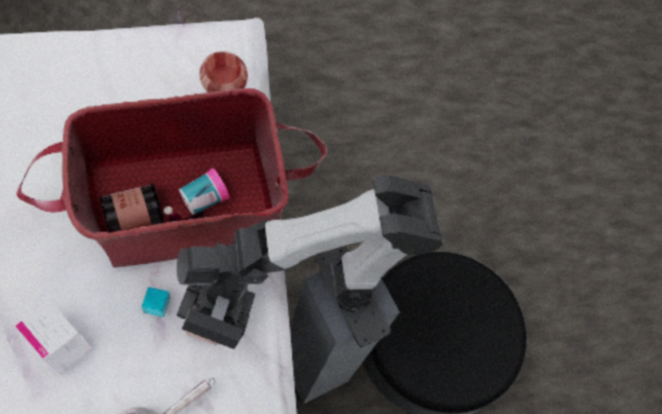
What's the depth of the white box at 44,338 in this frame? [centimeters] Just the number.
120

Need to know how much deeper the surface at 623,312 is than the teal block at 157,303. [centimeters] Just the number.
94

Camera-to-surface at 54,362 range? [centimeters] Just the number.
122

